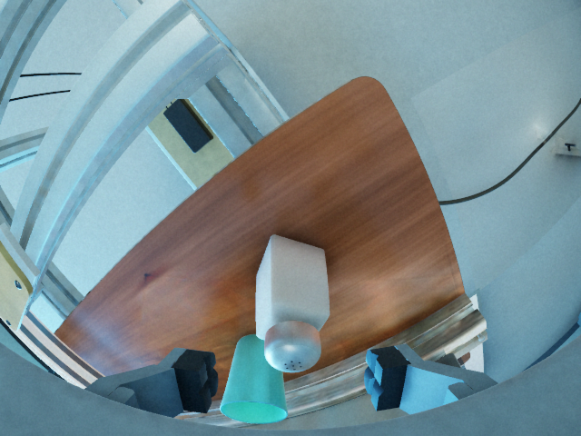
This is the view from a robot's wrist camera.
distance the turquoise cup @ x=245, y=389 to the spot at x=377, y=123 (m): 0.186
Euclidean the spot at x=31, y=194–the spot at x=208, y=258 (m): 0.131
range the spot at x=29, y=275 to the spot at x=247, y=173 (m): 0.191
depth to the turquoise cup @ x=245, y=389 (m): 0.143
the spot at x=29, y=275 distance to camera (m): 0.118
deeper object, the spot at x=208, y=258 vs the spot at x=422, y=386: spot at x=208, y=258
